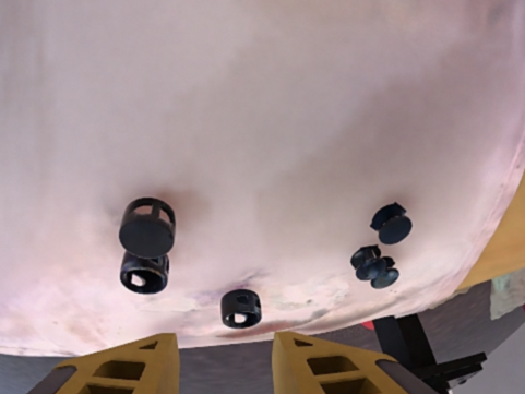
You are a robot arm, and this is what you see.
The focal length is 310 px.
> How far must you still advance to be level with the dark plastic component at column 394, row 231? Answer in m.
0.015 m
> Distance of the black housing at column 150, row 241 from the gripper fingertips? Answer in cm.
3.8 cm
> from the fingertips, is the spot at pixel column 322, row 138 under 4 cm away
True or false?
false
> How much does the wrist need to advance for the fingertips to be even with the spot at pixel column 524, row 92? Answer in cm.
0.6 cm
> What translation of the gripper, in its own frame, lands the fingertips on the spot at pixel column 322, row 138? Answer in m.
right: 0.027 m, then up: 0.059 m, then forward: 0.012 m
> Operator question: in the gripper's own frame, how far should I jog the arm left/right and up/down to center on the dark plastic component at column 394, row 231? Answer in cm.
right: 5.7 cm, then up: 2.9 cm
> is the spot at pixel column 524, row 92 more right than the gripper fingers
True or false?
true
